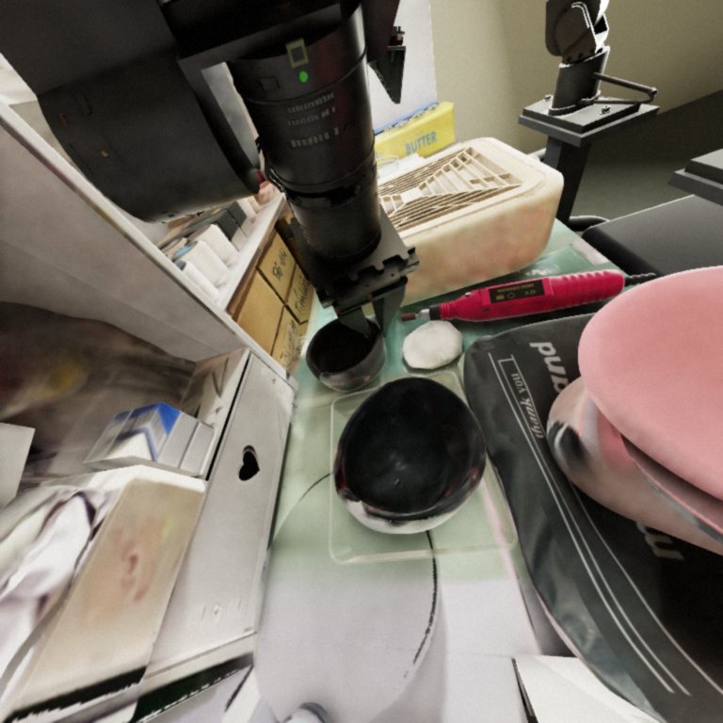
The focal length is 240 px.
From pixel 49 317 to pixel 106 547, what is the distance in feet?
0.590

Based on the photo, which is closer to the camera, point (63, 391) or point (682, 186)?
point (63, 391)

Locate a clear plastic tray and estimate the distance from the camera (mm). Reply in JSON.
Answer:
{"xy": [336, 518], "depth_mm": 177}

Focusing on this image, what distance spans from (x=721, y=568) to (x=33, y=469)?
1.191 ft

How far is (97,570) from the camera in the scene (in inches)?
3.82

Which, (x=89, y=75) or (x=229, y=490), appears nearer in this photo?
(x=89, y=75)

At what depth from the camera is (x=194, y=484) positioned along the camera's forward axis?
0.141 metres

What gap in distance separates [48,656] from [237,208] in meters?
0.367

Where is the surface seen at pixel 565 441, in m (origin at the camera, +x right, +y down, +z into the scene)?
(0.116, 0.046, 0.136)

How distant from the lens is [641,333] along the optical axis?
0.330ft

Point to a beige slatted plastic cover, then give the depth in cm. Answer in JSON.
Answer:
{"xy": [459, 241], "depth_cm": 24.3}

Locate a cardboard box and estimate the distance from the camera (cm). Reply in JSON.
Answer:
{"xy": [283, 344], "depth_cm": 31.7}

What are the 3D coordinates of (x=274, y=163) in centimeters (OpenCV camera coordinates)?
(-4.4, -10.0, 12.1)

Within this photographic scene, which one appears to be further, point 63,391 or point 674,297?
point 63,391

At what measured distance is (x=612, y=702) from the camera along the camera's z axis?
87mm

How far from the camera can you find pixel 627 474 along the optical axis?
92 mm

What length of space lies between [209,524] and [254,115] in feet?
0.731

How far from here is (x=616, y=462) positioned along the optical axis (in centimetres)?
9.6

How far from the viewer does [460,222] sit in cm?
23.7

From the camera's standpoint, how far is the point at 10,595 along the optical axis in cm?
8.0
